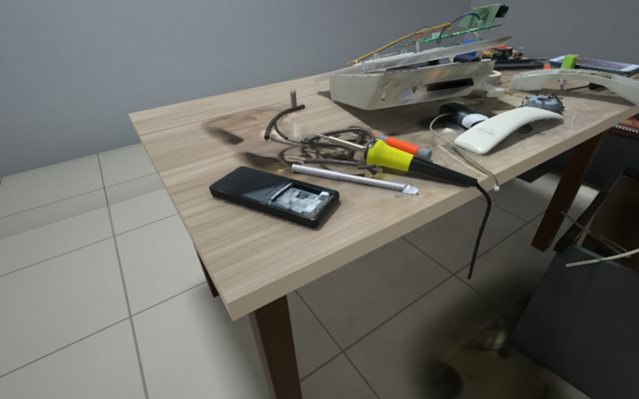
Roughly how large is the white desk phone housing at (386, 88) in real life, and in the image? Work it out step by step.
Actual span ≈ 25.9 cm
Edges: (331, 94), (485, 78)
Span in pixels = √((485 - 331)² + (94 - 78)²) = 155 px
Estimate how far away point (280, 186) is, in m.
0.352
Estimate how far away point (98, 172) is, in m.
1.523
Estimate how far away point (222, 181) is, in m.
0.366
